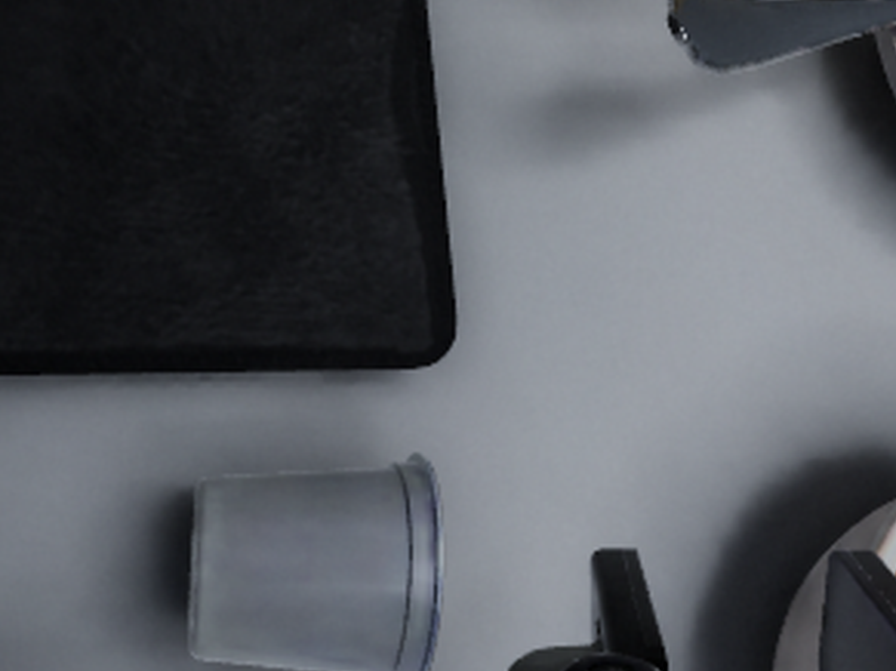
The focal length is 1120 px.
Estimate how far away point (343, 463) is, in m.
0.258
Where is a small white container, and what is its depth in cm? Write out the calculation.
Pixel: (343, 607)
Edges: (190, 567), (442, 567)
Size in pixels = 442 - 190 = 252 px
Real size ~ 4.7 cm
Distance from the camera = focal length * real size / size in pixels = 1120 * 4.7 / 252 = 20.9 cm
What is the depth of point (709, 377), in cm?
30.3
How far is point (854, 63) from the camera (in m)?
0.327
